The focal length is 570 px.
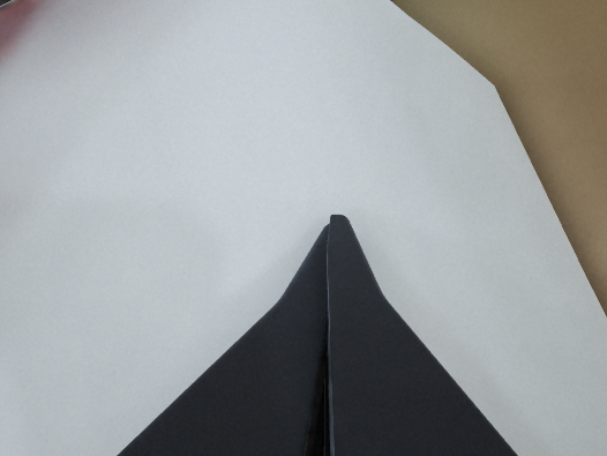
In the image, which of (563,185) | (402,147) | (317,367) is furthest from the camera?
(563,185)

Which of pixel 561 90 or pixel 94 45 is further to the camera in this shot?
pixel 561 90

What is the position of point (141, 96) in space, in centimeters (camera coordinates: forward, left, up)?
(12.6, 3.6, 2.9)

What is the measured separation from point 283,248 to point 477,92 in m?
0.073

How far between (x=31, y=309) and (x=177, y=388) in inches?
1.32

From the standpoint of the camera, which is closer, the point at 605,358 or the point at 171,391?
the point at 171,391

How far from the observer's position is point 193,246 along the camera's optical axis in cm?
11.6

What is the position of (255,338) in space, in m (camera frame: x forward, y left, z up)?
(0.072, 0.006, -0.014)

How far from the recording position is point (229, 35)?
0.429 ft

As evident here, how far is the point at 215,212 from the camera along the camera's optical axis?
11.8 cm

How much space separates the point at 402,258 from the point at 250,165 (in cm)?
3.8

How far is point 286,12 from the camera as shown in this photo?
0.440 feet

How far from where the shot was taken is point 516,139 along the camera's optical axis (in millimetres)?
152

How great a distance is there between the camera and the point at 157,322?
11.2 centimetres

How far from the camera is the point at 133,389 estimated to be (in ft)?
0.359

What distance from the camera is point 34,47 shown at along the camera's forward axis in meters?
0.131

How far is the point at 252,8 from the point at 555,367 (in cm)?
10.6

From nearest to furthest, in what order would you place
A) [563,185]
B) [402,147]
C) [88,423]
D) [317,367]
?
[317,367] → [88,423] → [402,147] → [563,185]

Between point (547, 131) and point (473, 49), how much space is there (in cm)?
3.3

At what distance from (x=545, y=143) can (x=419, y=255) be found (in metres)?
0.067

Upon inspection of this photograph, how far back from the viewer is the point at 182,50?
0.129 m

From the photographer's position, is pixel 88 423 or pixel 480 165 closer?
pixel 88 423

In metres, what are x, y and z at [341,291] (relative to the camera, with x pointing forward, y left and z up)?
(0.079, -0.005, -0.009)
